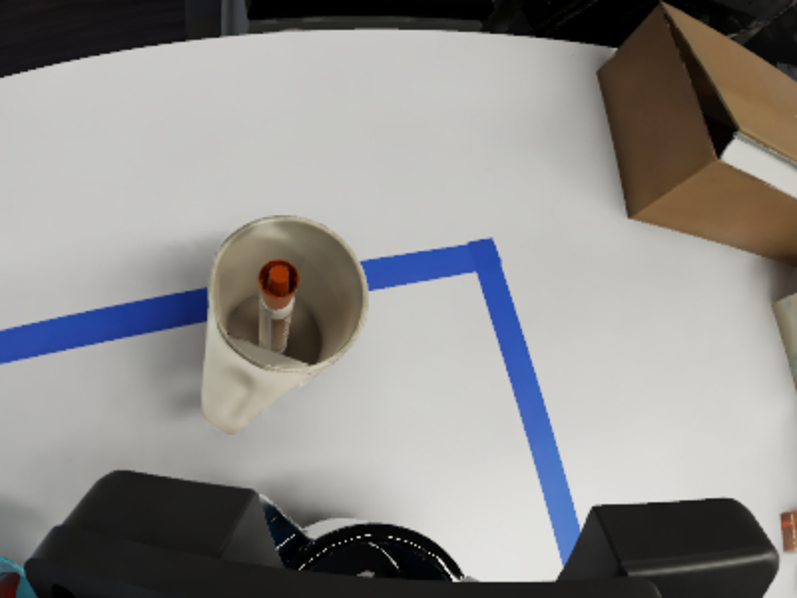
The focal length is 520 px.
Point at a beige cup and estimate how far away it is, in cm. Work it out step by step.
Pixel: (311, 250)
Edge pixels: (281, 396), (292, 215)
Span in pixels = sqrt((292 - 281)^2 + (396 - 215)^2) = 181 px
True span ≈ 9.1 cm
Depth = focal length * true span / span in pixels = 520 * 9.1 / 181 = 26.1 cm
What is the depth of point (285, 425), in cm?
32.6
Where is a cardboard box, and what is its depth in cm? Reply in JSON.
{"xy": [676, 100], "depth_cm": 40.6}
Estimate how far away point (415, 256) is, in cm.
39.0
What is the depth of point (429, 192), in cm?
41.0
